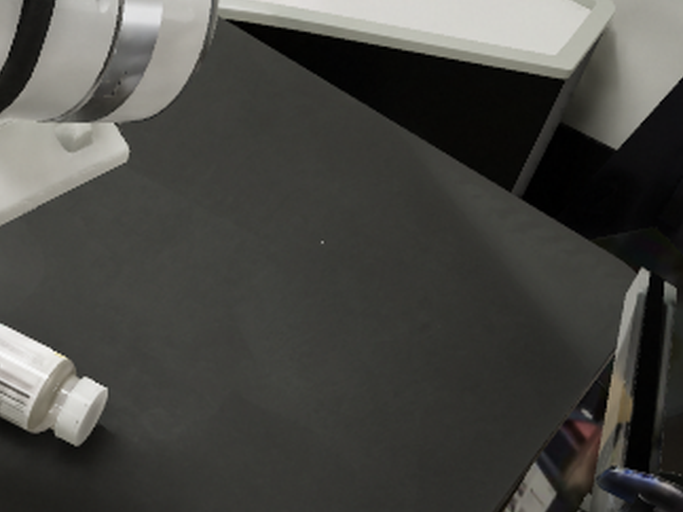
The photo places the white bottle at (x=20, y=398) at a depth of 853 millimeters.
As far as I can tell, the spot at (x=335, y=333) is 1036 millimeters from the camera.
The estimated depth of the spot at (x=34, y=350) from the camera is 867 millimeters.
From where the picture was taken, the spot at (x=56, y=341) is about 947 millimeters away.
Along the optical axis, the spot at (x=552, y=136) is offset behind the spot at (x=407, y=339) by 1138 millimeters.
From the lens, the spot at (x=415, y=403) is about 1007 millimeters away.
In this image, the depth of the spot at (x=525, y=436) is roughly 1015 millimeters.
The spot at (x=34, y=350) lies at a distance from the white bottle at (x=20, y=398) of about 32 millimeters.
